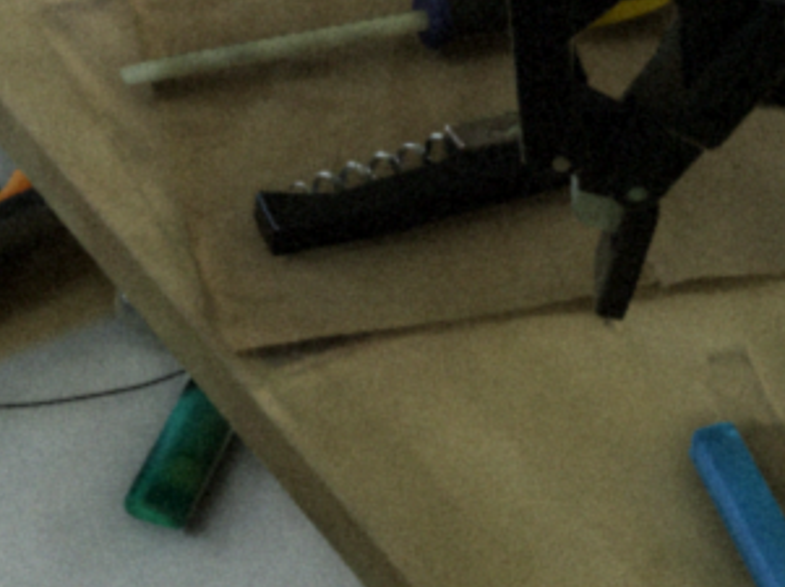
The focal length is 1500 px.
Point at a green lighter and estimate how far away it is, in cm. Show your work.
Pixel: (183, 450)
Endpoints: (153, 443), (211, 472)
Size in pixels = sqrt((211 - 153)^2 + (472 - 443)^2) = 65 px
Physical size: about 2.5 cm
Distance from the camera = focal length * physical size / size in pixels = 1500 * 2.5 / 65 = 57.7 cm
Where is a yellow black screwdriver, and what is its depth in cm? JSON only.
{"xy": [429, 16], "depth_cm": 49.3}
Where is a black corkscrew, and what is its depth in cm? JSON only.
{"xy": [452, 186], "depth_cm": 43.7}
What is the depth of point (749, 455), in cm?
38.9
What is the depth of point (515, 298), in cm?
42.6
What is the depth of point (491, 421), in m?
0.40
